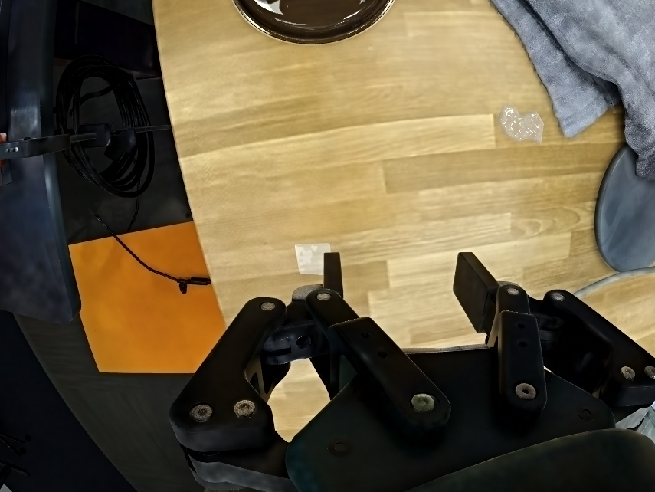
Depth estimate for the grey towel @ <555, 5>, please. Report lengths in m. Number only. 0.188
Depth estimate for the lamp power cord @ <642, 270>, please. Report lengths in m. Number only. 0.239
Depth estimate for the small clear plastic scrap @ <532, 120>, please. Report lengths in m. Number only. 0.238
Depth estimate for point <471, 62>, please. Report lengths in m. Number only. 0.226
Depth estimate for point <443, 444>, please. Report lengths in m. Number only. 0.065
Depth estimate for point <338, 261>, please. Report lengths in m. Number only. 0.150
